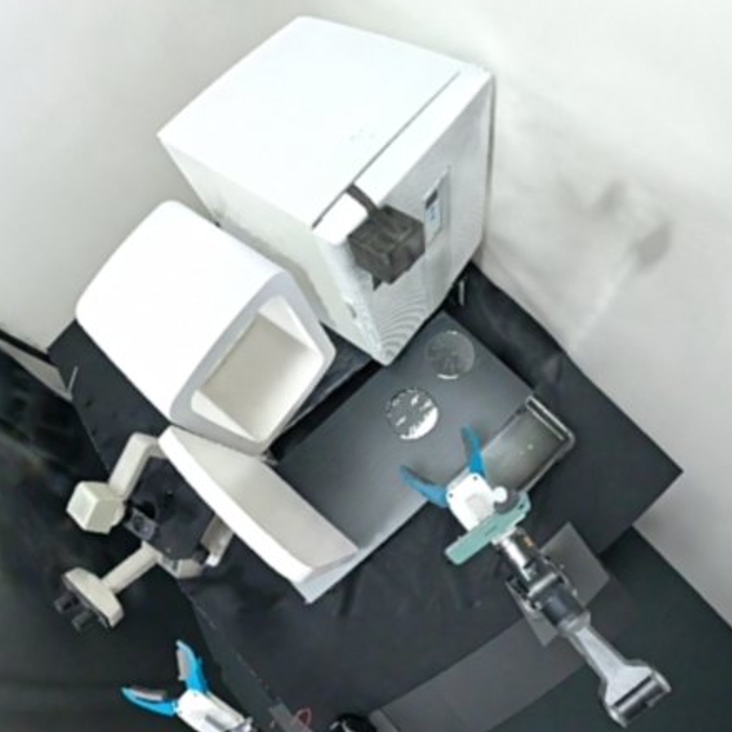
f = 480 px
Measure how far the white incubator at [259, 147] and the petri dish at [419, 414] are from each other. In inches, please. approximately 22.1 inches
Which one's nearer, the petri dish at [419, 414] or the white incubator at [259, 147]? the white incubator
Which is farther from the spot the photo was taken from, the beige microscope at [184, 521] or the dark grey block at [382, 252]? the beige microscope
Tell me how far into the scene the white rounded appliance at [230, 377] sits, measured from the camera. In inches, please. approximately 37.4 inches
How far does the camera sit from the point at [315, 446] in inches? approximately 36.3 inches
